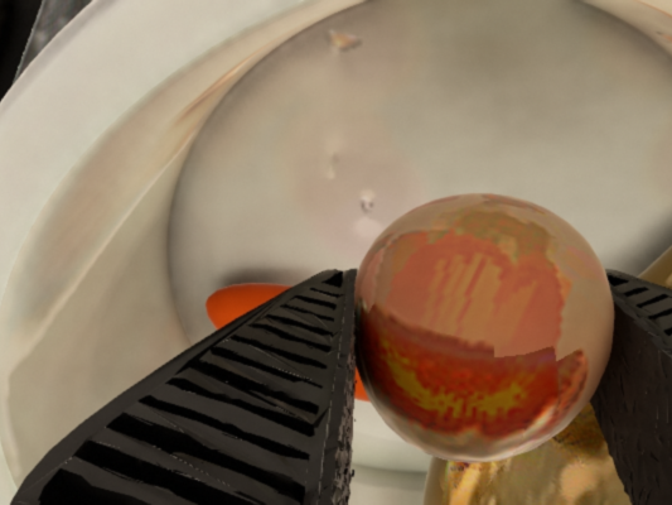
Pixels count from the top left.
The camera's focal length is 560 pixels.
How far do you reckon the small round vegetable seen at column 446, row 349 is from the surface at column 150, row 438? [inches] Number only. 1.3
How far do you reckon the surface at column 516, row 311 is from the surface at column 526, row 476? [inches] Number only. 5.1
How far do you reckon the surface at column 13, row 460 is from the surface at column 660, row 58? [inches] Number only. 8.1
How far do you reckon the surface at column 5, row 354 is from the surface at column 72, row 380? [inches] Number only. 1.4
